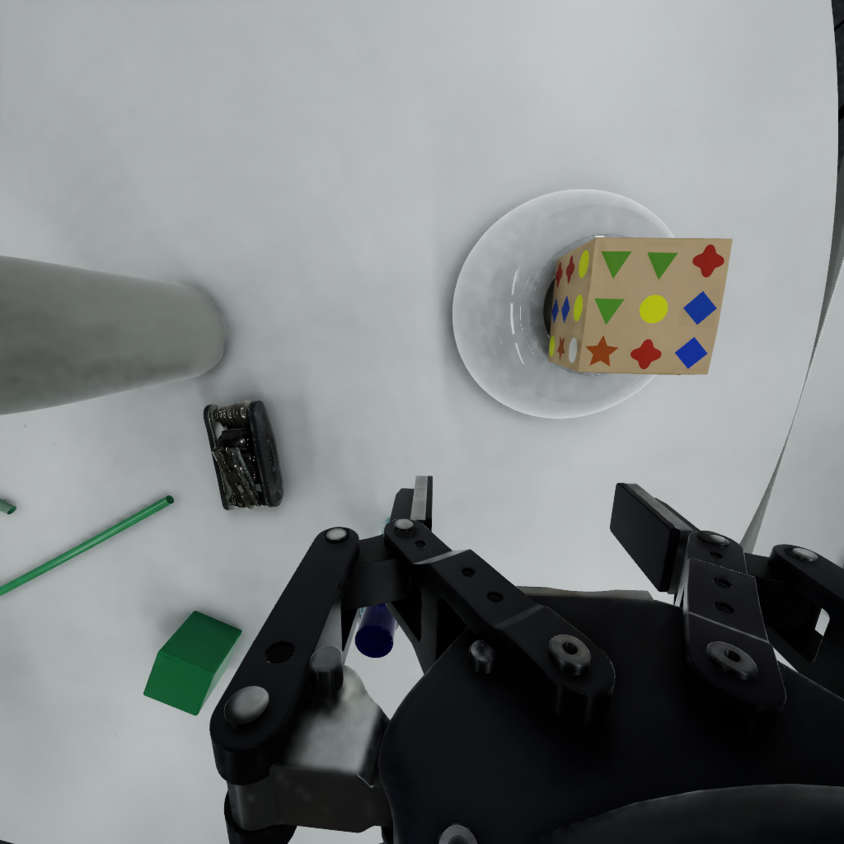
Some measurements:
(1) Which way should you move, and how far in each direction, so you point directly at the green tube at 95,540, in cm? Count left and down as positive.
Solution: [+33, +12]
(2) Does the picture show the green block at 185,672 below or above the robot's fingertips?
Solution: Below.
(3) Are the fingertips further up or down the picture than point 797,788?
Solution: Up.
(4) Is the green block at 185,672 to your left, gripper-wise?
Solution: Yes.
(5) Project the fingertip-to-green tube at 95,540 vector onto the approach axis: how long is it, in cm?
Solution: 14
